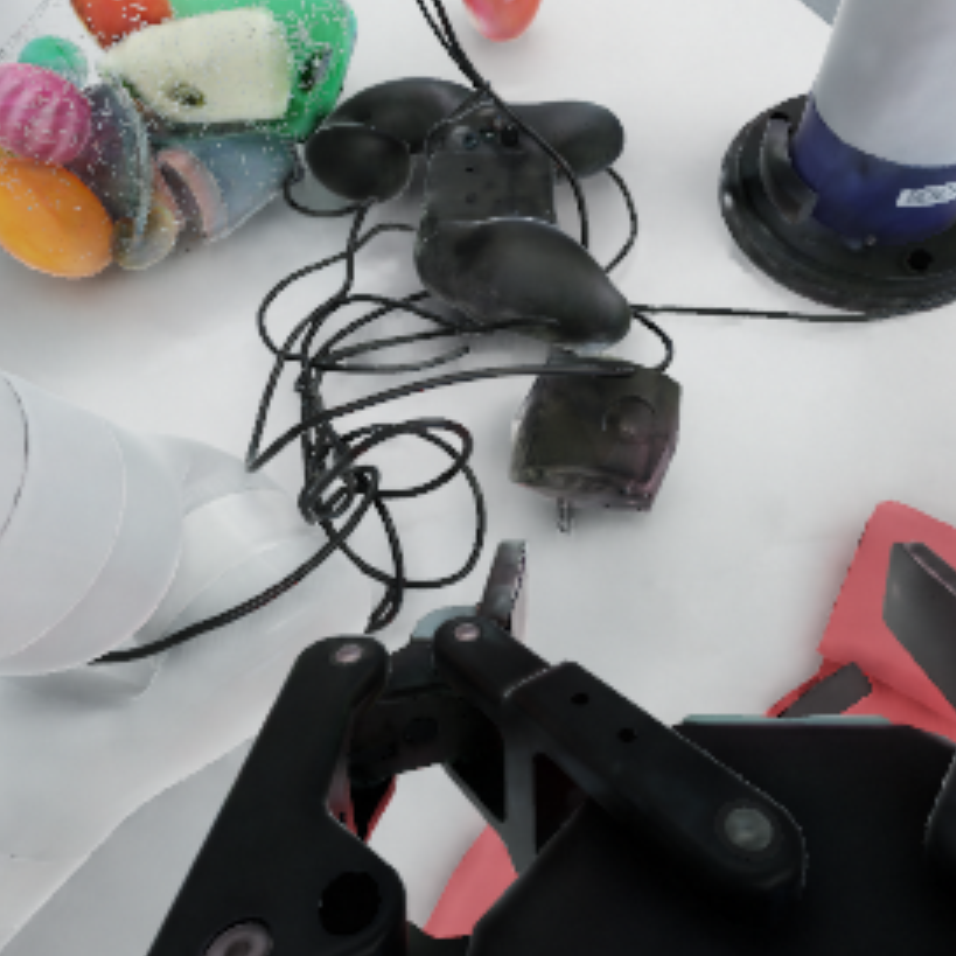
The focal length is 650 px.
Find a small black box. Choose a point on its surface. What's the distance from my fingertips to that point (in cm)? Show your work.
Where the fingertips would meet: at (698, 556), depth ≈ 16.9 cm
Small black box: at (614, 467), depth ≈ 24.7 cm
Forward = object depth - fingertip depth = 24.7 - 16.9 = 7.8 cm
Right of the fingertips ≈ -1.6 cm
Down from the fingertips ≈ -1.9 cm
Straight-line distance = sqrt(forward^2 + right^2 + down^2) = sqrt(7.8^2 + (-1.6)^2 + (-1.9)^2) = 8.2 cm
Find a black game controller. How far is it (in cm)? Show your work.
Position in the image: (516, 260)
Edges: (424, 286), (556, 219)
Size in pixels = sqrt((556 - 424)^2 + (286 - 219)^2) = 148 px
Physical size ≈ 7.1 cm
Depth = focal length * physical size / size in pixels = 650 * 7.1 / 148 = 31.2 cm
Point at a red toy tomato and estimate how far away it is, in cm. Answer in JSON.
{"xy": [495, 1], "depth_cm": 41.5}
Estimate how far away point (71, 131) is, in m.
0.331
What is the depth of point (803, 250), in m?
0.331
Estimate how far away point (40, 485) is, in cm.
13.9
